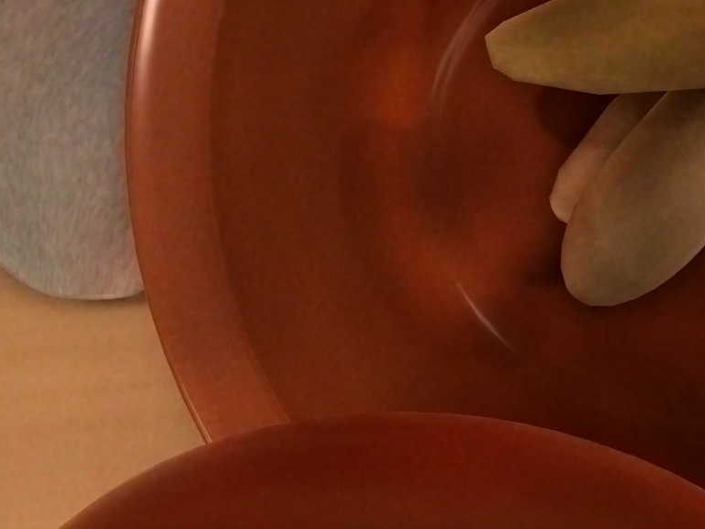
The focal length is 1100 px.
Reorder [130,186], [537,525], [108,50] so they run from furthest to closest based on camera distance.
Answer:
[108,50], [130,186], [537,525]

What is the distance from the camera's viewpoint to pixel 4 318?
0.192 meters

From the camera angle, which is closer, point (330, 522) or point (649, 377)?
point (330, 522)

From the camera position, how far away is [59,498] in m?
0.193

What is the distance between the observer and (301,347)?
149 mm

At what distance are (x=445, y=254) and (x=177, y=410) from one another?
2.12 inches

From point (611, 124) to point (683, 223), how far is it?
25mm

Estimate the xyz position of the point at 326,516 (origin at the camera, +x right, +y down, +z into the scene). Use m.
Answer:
(-0.002, 0.015, 0.065)

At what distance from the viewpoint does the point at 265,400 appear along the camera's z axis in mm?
142

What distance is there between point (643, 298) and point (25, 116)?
10.5 cm

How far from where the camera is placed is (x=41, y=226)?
0.183m

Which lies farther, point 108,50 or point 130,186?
point 108,50

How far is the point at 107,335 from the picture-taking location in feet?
0.627

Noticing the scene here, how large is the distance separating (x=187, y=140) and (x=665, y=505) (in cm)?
8.8

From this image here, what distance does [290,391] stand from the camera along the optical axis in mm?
145

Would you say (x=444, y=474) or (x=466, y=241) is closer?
(x=444, y=474)

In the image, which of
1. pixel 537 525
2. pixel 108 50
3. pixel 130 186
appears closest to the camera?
pixel 537 525

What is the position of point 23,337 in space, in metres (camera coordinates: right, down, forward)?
(-0.057, 0.013, 0.192)

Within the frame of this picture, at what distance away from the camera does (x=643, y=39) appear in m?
0.141

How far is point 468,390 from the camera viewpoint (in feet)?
0.557

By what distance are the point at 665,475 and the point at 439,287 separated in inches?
4.09

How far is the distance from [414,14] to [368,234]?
0.035 meters

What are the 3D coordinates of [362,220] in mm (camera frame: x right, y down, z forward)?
(1, -7, 167)
